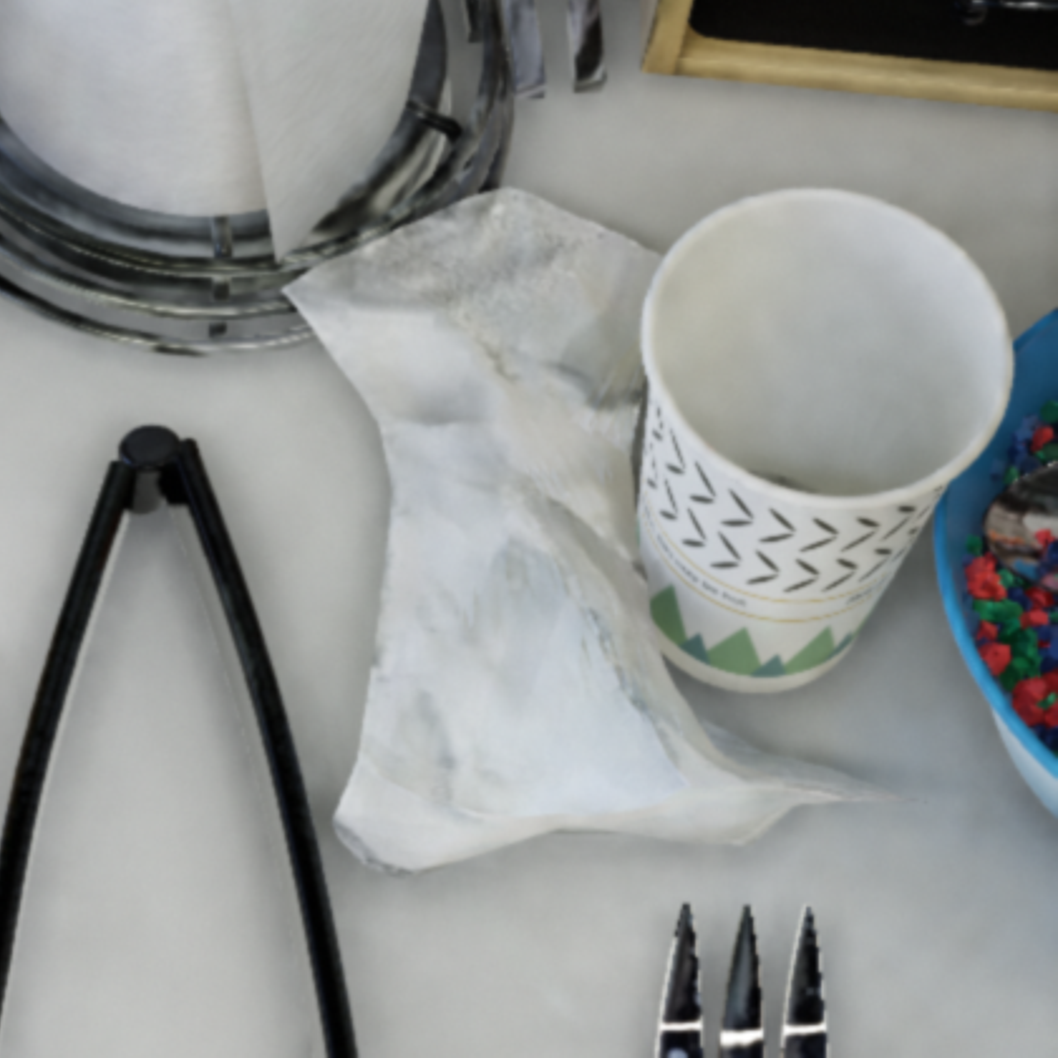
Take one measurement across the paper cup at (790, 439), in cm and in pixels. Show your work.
Physical size ≈ 8.1 cm
Edge pixels: (645, 437), (989, 442)
Size in the image = sqrt((989 - 645)^2 + (442 - 437)^2) = 344 px
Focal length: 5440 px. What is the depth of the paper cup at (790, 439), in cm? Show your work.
Depth = focal length * physical size / size in the image = 5440 * 8.1 / 344 = 128.1 cm
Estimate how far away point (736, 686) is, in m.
1.344
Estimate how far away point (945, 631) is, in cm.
136.1
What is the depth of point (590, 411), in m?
1.371
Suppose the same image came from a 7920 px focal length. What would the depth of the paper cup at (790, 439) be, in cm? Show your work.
Depth = focal length * physical size / size in the image = 7920 * 8.1 / 344 = 186.5 cm
